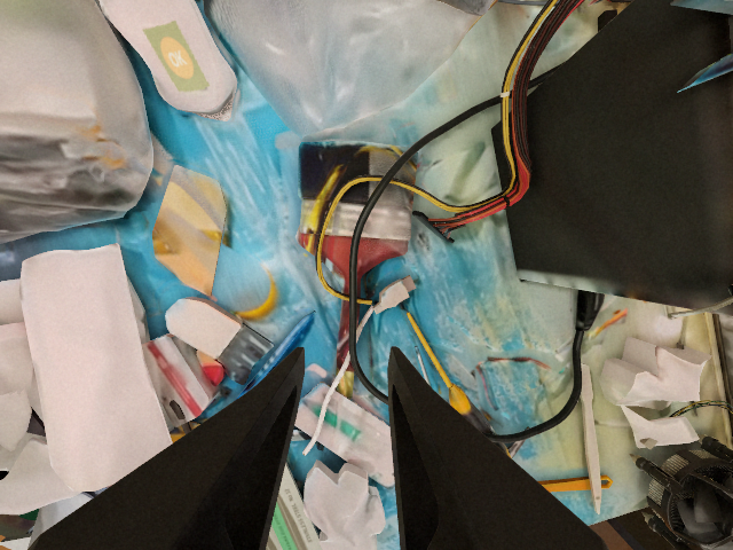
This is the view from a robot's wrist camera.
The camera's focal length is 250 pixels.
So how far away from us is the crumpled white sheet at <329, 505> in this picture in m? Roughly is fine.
Depth: 0.24 m.

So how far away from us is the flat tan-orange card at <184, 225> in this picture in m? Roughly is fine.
Depth: 0.24 m.

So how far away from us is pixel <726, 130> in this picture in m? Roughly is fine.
Depth: 0.10 m.

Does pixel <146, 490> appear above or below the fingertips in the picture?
Pixel <146, 490> appears below the fingertips in the picture.

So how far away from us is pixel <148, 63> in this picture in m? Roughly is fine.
Depth: 0.21 m.

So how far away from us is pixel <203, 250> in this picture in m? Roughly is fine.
Depth: 0.24 m.

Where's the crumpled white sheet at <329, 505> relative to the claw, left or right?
My answer: left.

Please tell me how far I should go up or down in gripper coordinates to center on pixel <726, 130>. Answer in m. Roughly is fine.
For the arm to point straight at pixel <726, 130>, its up/down shift in the gripper's frame is 0.09 m up.

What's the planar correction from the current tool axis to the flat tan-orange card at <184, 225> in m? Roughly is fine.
You'd go 0.16 m to the left and 0.02 m up.

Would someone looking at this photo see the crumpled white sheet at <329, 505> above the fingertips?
No.

